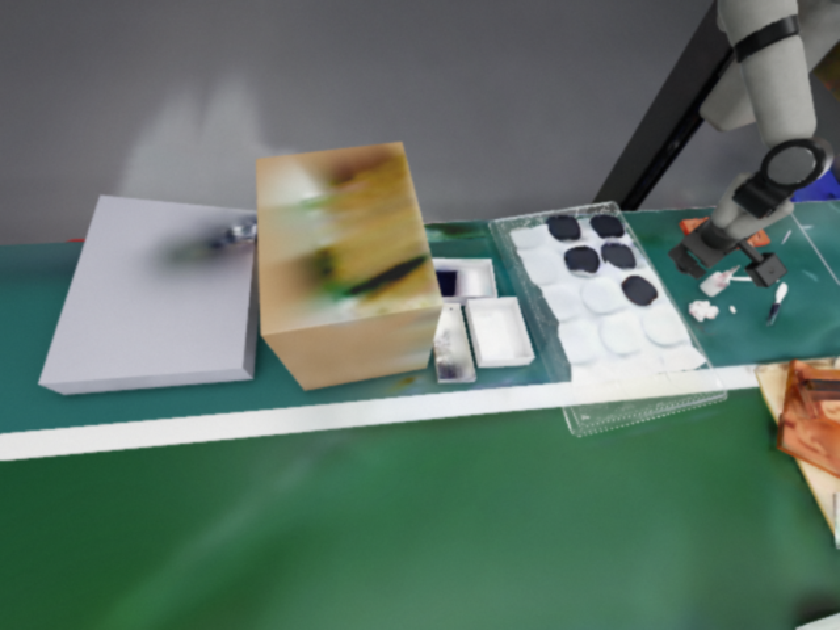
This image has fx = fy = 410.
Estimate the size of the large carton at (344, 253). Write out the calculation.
Actual size: about 39.2 cm
Edge pixels: (332, 149), (359, 380)
Size in pixels = sqrt((359 - 332)^2 + (380 - 149)^2) = 233 px
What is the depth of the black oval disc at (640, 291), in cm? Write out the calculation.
Actual size: about 7.3 cm
Edge pixels: (626, 278), (651, 302)
Size in pixels = sqrt((651 - 626)^2 + (302 - 278)^2) = 35 px
Depth = focal length * actual size / size in pixels = 410 * 7.3 / 35 = 85.5 cm
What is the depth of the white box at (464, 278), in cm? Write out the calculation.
Actual size: about 9.0 cm
Edge pixels: (461, 258), (468, 299)
Size in pixels = sqrt((468 - 461)^2 + (299 - 258)^2) = 42 px
Depth = focal length * actual size / size in pixels = 410 * 9.0 / 42 = 87.9 cm
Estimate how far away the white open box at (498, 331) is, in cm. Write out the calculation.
Actual size: about 14.6 cm
Edge pixels: (491, 298), (507, 366)
Size in pixels = sqrt((507 - 491)^2 + (366 - 298)^2) = 70 px
Depth = focal length * actual size / size in pixels = 410 * 14.6 / 70 = 85.5 cm
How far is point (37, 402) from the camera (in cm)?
73.3
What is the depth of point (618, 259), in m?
0.931
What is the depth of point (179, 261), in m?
0.808
